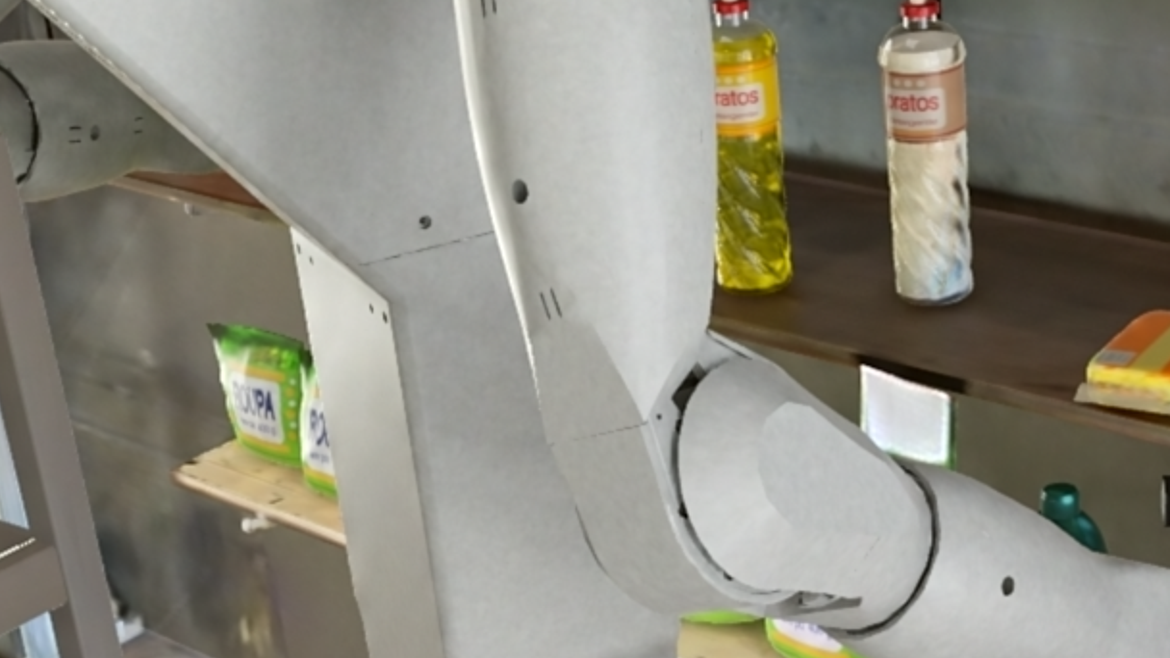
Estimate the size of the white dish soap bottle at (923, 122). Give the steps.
True span ≈ 21.9 cm
Edge pixels: (920, 17), (929, 305)
Span in the image = √((929 - 920)² + (305 - 17)²) = 288 px
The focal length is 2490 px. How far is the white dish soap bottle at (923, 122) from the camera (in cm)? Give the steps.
Depth = focal length × true span / span in the image = 2490 × 21.9 / 288 = 189.3 cm
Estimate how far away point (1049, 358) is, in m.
1.79
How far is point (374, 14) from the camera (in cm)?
131.9
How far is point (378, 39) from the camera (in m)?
1.32
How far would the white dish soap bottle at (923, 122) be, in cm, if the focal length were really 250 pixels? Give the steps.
Depth = focal length × true span / span in the image = 250 × 21.9 / 288 = 19.0 cm
